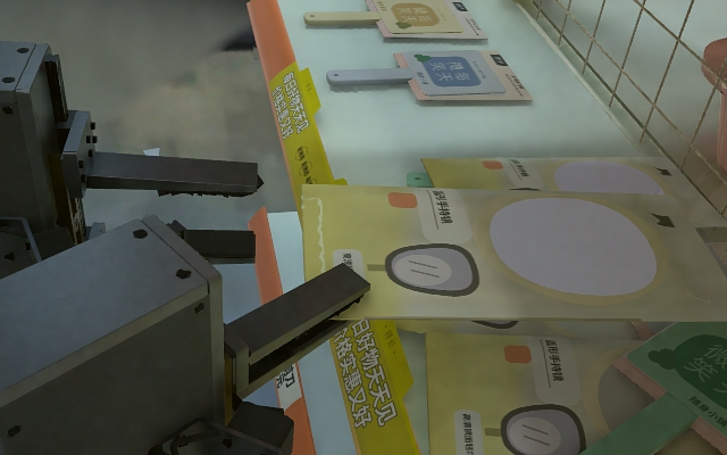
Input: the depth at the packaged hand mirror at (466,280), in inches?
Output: approximately 16 in
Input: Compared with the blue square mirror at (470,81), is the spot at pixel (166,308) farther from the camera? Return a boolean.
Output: false
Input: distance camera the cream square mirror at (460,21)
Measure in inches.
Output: approximately 35 in
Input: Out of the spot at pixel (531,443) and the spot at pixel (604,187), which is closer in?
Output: the spot at pixel (531,443)
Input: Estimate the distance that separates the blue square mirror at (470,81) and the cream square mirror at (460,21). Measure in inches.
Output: approximately 5 in
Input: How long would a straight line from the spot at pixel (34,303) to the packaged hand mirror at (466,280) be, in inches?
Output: approximately 8 in
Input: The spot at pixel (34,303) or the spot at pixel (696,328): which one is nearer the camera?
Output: the spot at pixel (34,303)
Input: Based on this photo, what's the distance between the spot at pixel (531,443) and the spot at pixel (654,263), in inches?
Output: approximately 5 in
